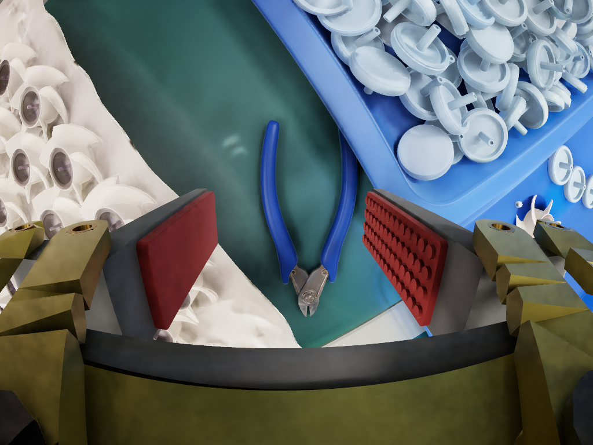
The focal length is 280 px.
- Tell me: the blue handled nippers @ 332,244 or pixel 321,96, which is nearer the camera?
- I'd say pixel 321,96.
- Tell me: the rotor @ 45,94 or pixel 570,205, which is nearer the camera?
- I'd say the rotor @ 45,94.
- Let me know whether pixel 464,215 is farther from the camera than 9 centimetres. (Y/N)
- Y.
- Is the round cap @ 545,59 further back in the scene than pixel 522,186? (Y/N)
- N.
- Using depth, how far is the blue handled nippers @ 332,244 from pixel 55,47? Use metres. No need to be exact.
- Approximately 0.21 metres.
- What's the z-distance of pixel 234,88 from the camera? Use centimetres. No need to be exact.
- The camera is 14 centimetres from pixel 234,88.
